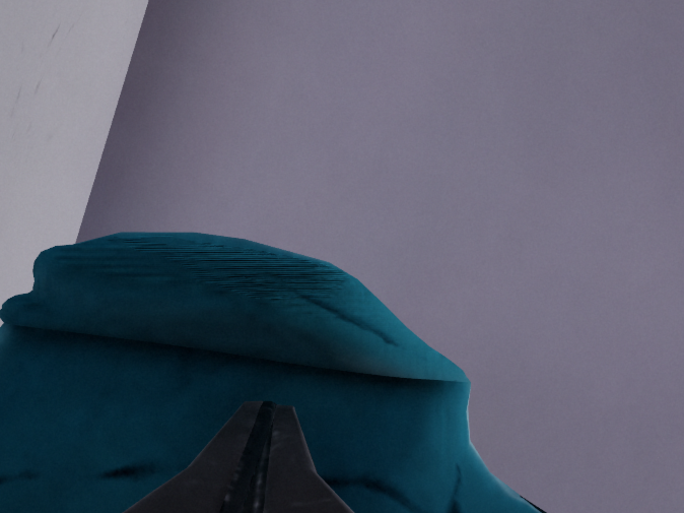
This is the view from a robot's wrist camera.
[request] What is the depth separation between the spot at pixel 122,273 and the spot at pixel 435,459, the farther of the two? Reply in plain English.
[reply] Roughly 3.0 centimeters farther from the camera.
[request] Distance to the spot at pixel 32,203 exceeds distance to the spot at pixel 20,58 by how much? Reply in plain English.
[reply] 7.8 centimeters.
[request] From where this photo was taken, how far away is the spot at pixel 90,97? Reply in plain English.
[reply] Close to 48.0 centimeters.
